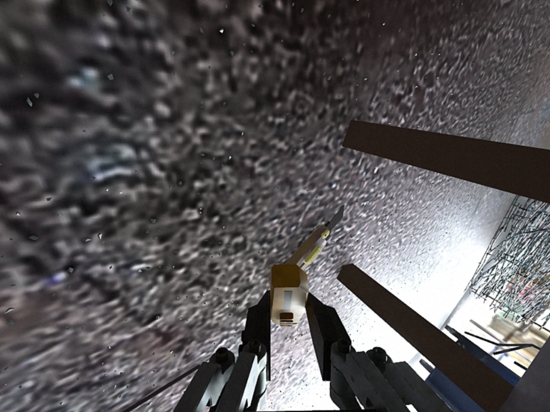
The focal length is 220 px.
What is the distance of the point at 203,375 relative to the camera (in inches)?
2.69

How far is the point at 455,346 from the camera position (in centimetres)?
25.9

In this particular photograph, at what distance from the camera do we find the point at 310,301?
0.132 metres

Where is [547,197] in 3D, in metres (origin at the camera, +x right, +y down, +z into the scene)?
(0.156, -0.004, 0.127)

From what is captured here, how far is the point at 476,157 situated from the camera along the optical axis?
5.99 inches

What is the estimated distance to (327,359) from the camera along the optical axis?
0.097m

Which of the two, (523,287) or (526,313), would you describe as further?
(526,313)

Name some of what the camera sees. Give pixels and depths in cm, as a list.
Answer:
- low bench [544, 377]: 17.2 cm
- yellow utility knife [286, 297]: 12.6 cm
- thin dark wire [152, 394]: 24.3 cm

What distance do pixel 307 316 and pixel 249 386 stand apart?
0.247 feet

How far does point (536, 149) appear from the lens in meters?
0.131

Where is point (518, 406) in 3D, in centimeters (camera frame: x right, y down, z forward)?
(19.6, 16.2, 17.6)

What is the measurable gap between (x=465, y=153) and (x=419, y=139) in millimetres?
34

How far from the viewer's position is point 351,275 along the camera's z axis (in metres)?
0.351

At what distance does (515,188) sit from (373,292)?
0.230 meters

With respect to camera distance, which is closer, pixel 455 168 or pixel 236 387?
pixel 236 387

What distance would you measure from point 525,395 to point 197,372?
27.5cm

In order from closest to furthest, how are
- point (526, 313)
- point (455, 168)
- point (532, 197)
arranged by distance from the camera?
point (532, 197), point (455, 168), point (526, 313)

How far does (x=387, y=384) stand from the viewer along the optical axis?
2.61 inches
